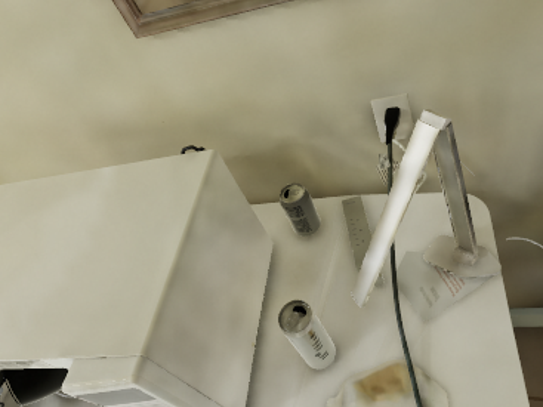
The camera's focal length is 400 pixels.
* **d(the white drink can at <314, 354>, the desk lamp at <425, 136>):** 16 inches
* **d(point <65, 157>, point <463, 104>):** 36 inches
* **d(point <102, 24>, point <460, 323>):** 32 inches
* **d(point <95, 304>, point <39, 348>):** 3 inches
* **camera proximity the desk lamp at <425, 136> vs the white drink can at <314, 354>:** The desk lamp
